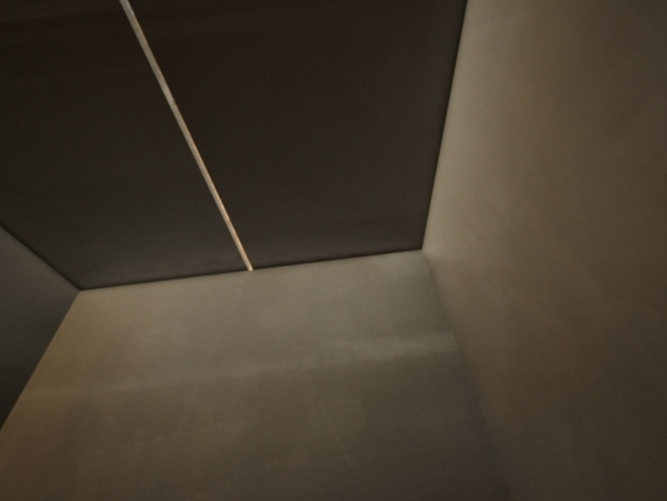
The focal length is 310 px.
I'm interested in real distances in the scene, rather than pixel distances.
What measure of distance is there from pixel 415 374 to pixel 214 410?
1.161 ft

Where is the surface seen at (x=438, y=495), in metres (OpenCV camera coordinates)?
(0.147, 0.343, 0.431)

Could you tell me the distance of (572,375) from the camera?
0.913 feet

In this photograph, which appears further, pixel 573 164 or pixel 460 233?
pixel 460 233

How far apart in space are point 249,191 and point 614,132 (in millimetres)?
510

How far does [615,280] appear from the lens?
0.222 meters

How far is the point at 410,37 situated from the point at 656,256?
38.1 cm

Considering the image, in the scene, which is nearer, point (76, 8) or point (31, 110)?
point (76, 8)

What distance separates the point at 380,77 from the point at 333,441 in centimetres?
55.9

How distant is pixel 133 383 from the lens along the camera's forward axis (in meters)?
0.582

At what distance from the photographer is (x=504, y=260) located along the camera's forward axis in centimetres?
37.0

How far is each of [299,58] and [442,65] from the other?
20.6 cm

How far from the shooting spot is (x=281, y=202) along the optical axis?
603 mm

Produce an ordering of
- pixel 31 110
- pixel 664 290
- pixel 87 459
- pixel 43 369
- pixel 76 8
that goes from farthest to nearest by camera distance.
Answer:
pixel 43 369 → pixel 87 459 → pixel 31 110 → pixel 76 8 → pixel 664 290

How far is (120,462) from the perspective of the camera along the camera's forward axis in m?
0.498

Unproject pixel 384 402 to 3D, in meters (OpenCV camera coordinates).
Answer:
(0.087, 0.254, 0.518)

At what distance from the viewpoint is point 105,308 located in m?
0.704

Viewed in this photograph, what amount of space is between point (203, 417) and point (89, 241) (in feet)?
1.389

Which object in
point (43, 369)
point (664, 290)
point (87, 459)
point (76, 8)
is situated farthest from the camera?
point (43, 369)

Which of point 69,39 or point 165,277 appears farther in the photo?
point 165,277

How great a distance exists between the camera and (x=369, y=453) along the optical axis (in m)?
0.472

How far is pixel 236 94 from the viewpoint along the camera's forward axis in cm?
45.2

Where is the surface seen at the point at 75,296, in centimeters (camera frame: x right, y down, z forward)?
(-60.1, 10.7, 73.2)
